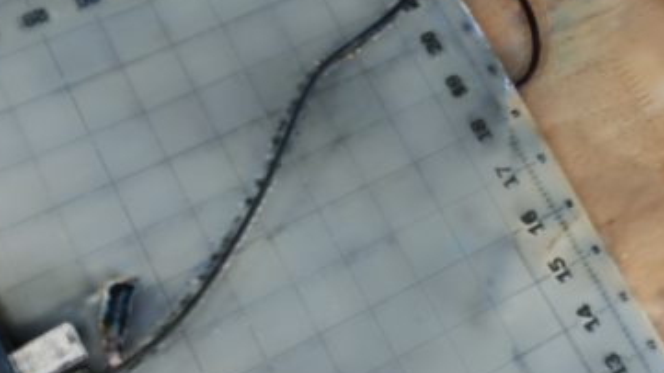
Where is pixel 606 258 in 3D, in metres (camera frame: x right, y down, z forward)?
(0.132, 0.034, 0.284)

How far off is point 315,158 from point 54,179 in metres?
0.115

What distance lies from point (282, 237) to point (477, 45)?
13.7 centimetres

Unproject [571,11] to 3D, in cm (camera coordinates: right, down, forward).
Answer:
(12.8, -9.2, 32.7)

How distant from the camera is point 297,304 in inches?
10.73

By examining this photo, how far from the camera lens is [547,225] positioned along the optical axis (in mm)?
287

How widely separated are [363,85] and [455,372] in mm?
142

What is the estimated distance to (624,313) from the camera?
0.276m

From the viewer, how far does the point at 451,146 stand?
11.64 inches

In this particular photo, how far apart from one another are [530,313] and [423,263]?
54 mm

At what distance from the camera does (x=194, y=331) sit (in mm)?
267

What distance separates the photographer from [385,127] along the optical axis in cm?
29.7

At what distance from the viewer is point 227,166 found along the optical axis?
29.1cm

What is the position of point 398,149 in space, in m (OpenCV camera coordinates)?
(0.033, -0.017, 0.294)

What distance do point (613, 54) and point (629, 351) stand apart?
155mm

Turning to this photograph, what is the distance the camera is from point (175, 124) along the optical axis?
0.296 m

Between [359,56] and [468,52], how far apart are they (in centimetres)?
5.4

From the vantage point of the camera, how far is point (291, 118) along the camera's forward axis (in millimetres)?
295
